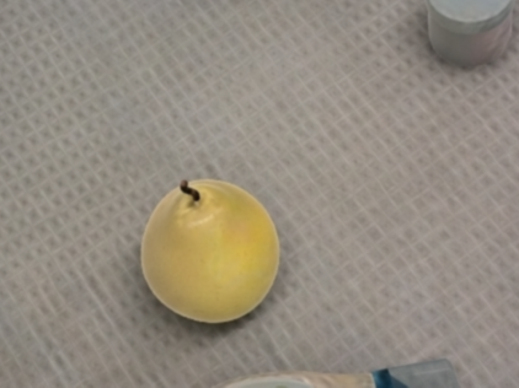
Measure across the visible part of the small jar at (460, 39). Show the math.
Real span ≈ 4.7 cm
Edge pixels: (430, 39), (510, 39)
Span in the image = 510 - 430 = 80 px
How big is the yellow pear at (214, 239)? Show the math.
Real span ≈ 7.6 cm
Edge pixels: (188, 317), (233, 184)
Span in the image = sqrt((233 - 188)^2 + (317 - 184)^2) = 140 px
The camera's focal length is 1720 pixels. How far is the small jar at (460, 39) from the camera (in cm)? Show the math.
Depth = focal length * real span / span in the image = 1720 * 4.7 / 80 = 101.0 cm
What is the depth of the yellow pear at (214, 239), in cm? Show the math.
Depth = focal length * real span / span in the image = 1720 * 7.6 / 140 = 93.4 cm
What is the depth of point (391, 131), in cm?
100.1
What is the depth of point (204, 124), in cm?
101.9
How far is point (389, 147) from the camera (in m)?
0.996
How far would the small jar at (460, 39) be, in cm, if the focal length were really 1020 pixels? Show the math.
Depth = focal length * real span / span in the image = 1020 * 4.7 / 80 = 59.9 cm
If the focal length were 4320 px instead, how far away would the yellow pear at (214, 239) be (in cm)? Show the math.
Depth = focal length * real span / span in the image = 4320 * 7.6 / 140 = 234.5 cm
